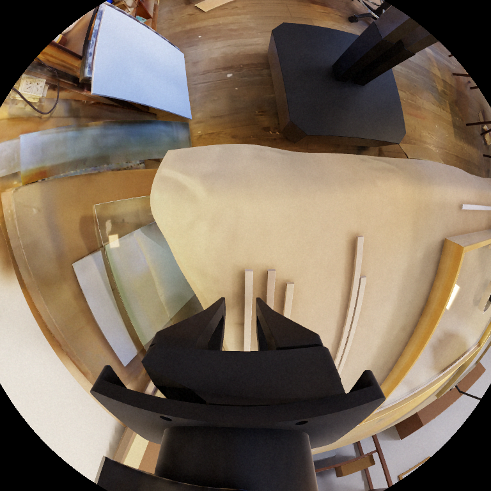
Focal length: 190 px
the long strip located at (360,242) lateral position vs fingertips	Right: 93 millimetres
lateral correction for the point at (185,247)	Left
the long strip located at (360,242) depth along approach from the fingertips	6 millimetres
forward distance from fingertips along the approach axis to the point at (226,258)	11 millimetres
the point at (389,341) axial distance ahead of gripper	12 millimetres
sideways offset of the point at (389,341) from fingertips	Right: 194 millimetres
the point at (226,258) left or right of hand	Left
